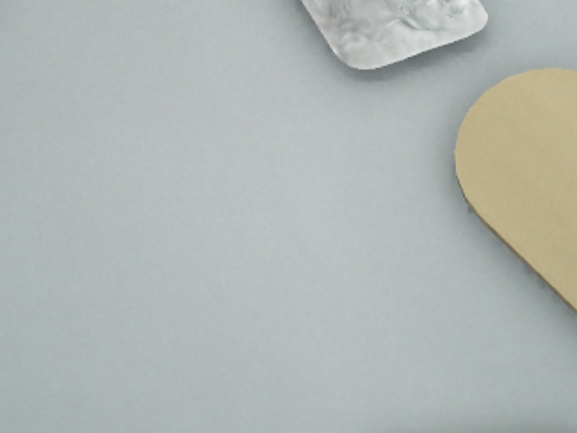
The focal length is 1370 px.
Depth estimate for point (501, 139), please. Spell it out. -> thirteen centimetres
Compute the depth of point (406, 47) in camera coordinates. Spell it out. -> fourteen centimetres
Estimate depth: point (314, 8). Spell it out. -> fourteen centimetres
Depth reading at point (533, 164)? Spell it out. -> thirteen centimetres
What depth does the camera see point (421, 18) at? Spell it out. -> fourteen centimetres
